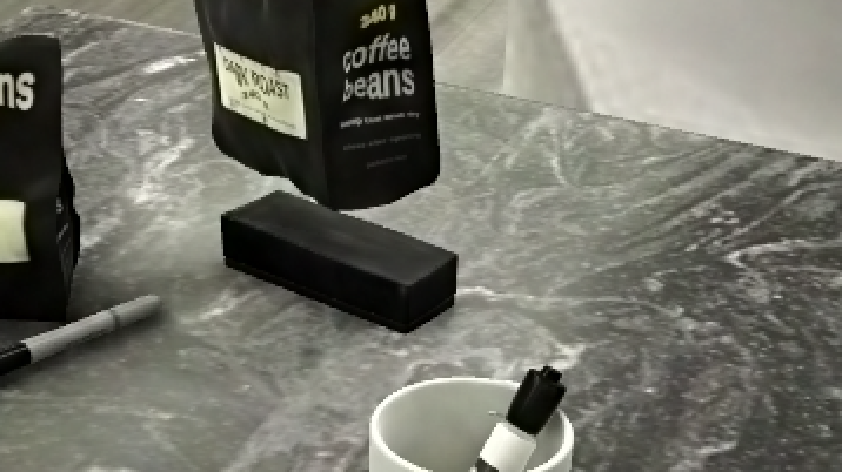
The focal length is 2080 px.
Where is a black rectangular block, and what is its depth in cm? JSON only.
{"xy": [365, 264], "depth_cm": 108.7}
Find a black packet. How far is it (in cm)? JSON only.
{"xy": [274, 19], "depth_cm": 100.4}
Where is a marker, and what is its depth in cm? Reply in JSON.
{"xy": [118, 313], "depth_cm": 106.5}
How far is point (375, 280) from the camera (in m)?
1.081
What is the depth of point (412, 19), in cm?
101.7
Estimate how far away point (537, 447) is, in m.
0.865
